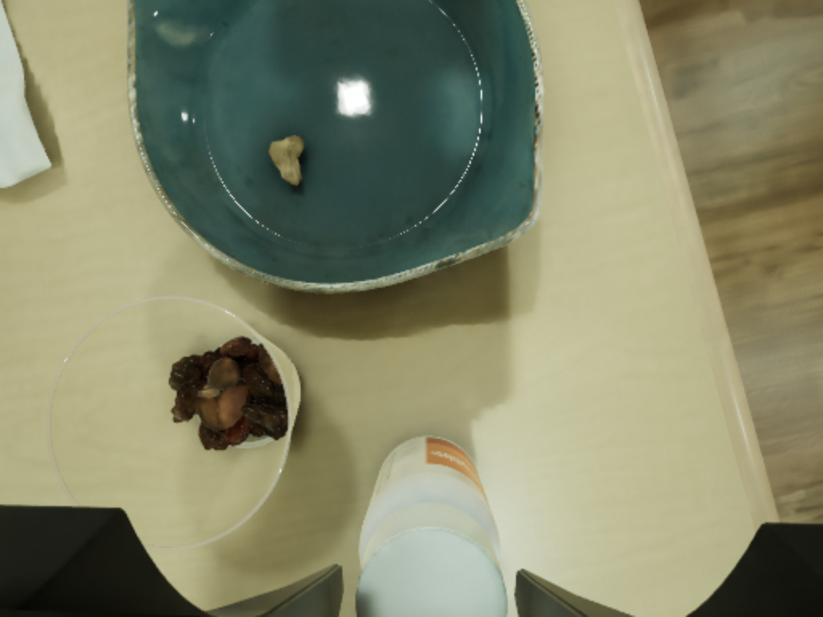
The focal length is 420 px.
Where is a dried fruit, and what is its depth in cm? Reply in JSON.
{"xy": [267, 418], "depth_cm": 19.4}
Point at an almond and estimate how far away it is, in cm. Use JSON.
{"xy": [229, 404], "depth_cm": 19.7}
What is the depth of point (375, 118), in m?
0.207
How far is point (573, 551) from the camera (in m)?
0.207
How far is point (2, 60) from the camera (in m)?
0.223
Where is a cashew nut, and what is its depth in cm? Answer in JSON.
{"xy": [286, 164], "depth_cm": 19.6}
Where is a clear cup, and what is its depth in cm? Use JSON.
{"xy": [106, 460], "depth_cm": 16.5}
